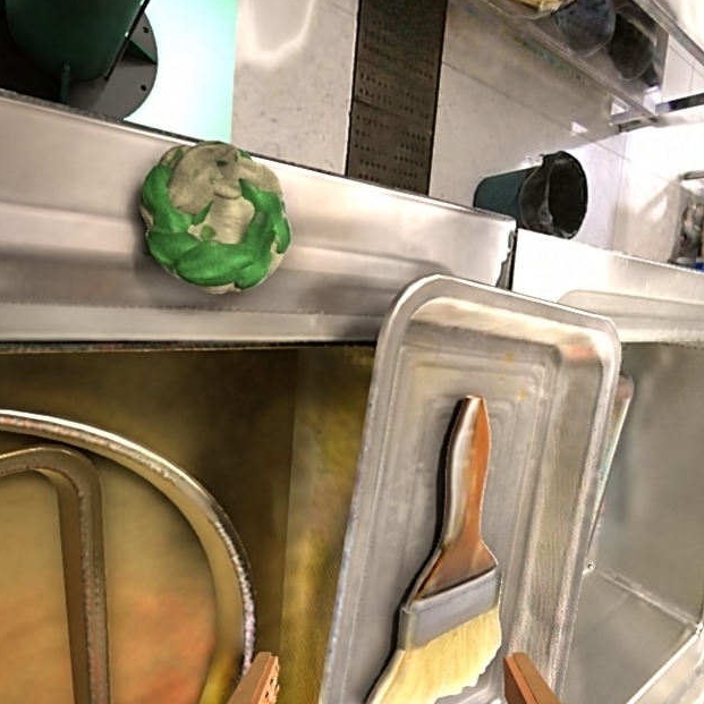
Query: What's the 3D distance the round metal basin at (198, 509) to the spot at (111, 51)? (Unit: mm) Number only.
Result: 633
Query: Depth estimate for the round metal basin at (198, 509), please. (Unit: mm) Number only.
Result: 293
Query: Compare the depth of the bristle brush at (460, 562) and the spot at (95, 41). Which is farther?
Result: spot at (95, 41)
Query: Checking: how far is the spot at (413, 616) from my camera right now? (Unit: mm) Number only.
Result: 259
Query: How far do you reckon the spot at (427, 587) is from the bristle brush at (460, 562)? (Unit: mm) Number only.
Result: 25
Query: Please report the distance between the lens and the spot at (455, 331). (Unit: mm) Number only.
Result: 259
